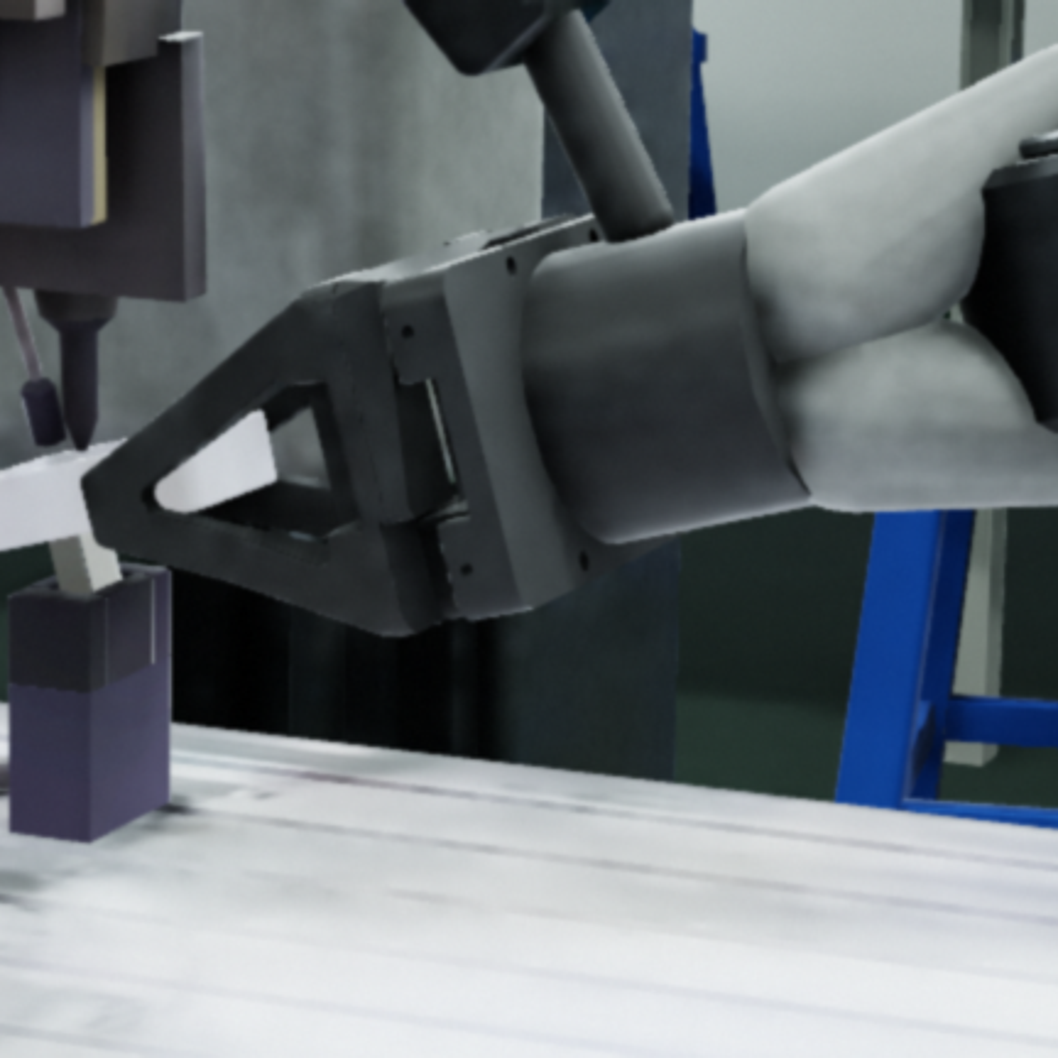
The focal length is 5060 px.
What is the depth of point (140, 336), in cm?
114.1
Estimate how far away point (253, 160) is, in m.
1.12
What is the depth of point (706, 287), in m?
0.93
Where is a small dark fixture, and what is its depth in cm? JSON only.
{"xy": [91, 660], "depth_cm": 100.4}
